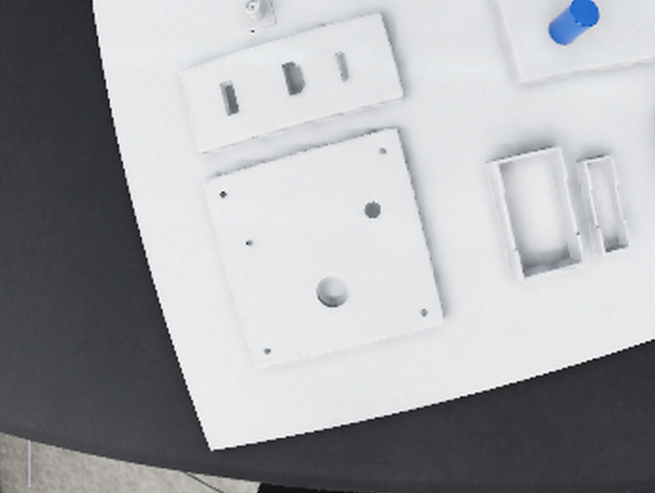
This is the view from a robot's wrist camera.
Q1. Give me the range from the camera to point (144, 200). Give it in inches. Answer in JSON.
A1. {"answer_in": 12.1}

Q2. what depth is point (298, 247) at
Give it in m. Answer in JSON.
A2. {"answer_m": 0.294}

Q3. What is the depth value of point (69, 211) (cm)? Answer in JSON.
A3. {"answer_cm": 32.0}

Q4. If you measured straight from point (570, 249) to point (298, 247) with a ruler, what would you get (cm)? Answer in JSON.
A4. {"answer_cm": 15.3}

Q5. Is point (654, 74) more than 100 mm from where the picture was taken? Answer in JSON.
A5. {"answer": true}

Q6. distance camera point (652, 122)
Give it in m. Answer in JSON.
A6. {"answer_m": 0.276}

